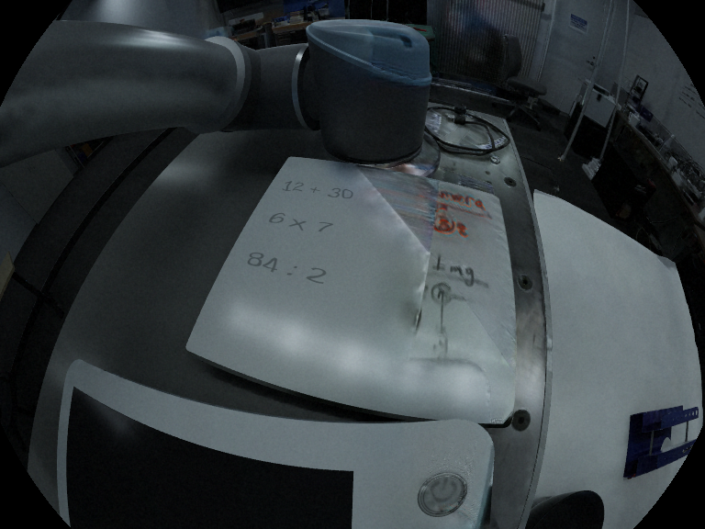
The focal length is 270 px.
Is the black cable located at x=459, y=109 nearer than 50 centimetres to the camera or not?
yes

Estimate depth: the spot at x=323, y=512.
8.8 centimetres

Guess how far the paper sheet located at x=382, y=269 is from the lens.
18.2 centimetres

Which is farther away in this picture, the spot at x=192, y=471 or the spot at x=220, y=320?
the spot at x=220, y=320

